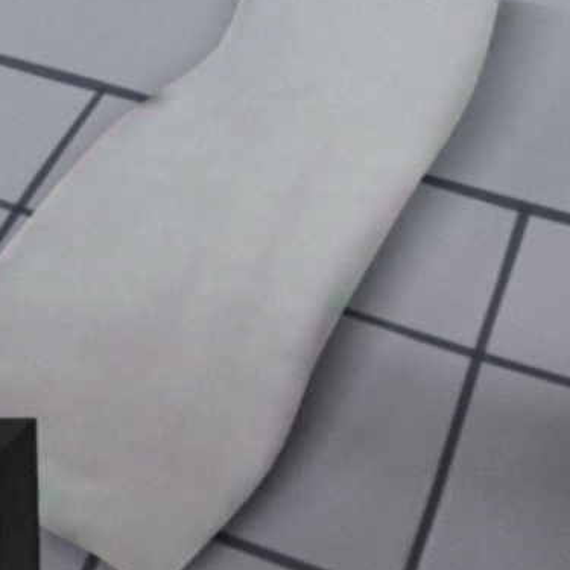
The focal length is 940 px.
the spot at (365,158) depth	0.258 m
the white paper towel at pixel (148,402) camera depth	0.240 m
range delta the spot at (248,90) minus the spot at (541,459)	0.056 m
depth to the spot at (452,438)	0.239 m
